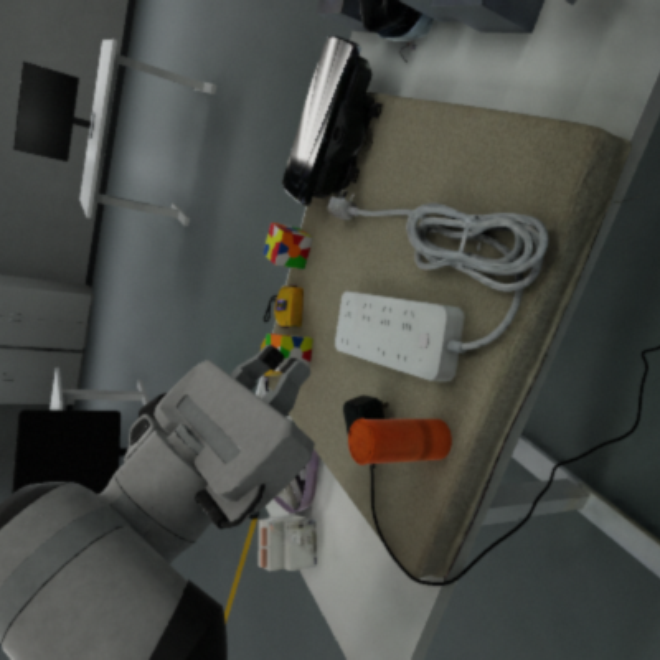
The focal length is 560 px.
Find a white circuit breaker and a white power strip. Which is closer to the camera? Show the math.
White circuit breaker: at (292, 546), depth ≈ 87.2 cm
White power strip: at (406, 332), depth ≈ 64.2 cm
Comparison: 64.2 < 87.2
Closer to the camera: white power strip
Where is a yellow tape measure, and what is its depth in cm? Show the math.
Pixel: (291, 309)
Edges: (282, 328), (286, 285)
Size in pixels = √((286 − 282)² + (328 − 285)²) = 43 px
True size ≈ 7.1 cm
Distance from the camera = focal length × true size ÷ size in pixels = 560 × 7.1 ÷ 43 = 92.5 cm
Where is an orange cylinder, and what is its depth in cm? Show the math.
Pixel: (429, 434)
Edges: (348, 442), (452, 442)
Size in pixels = 452 − 348 = 104 px
True size ≈ 11.4 cm
Distance from the camera = focal length × true size ÷ size in pixels = 560 × 11.4 ÷ 104 = 61.4 cm
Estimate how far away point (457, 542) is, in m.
0.629
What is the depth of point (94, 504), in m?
0.372
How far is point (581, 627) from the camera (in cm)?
131.7
